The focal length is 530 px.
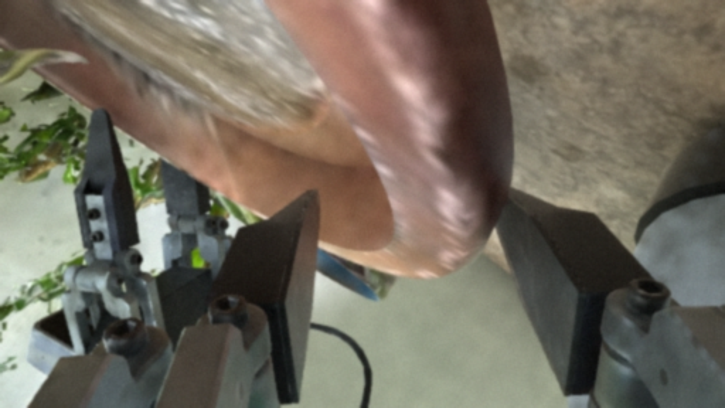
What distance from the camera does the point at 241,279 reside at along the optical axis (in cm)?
8.6

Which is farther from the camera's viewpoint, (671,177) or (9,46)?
(671,177)

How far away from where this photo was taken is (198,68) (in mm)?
189

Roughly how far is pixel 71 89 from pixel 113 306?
100mm

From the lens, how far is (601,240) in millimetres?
93

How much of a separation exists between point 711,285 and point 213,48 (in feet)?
0.743

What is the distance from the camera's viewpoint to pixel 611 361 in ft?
0.242

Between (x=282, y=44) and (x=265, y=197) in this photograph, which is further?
(x=265, y=197)

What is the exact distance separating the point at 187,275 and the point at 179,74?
0.377ft

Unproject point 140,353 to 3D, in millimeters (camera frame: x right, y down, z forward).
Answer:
(-29, 19, 69)

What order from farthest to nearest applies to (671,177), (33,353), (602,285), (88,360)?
(671,177) → (33,353) → (602,285) → (88,360)

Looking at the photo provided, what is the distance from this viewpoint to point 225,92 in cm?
19.7

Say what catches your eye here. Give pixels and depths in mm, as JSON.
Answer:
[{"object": "leafy plant", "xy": [38, 140], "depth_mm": 511}]

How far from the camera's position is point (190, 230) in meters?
0.288

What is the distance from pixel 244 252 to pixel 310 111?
0.252ft

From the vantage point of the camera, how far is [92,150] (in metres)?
0.229

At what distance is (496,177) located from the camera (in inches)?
2.85

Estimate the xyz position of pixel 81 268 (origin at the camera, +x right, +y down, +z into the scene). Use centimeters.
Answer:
(-12.1, 2.8, 22.8)
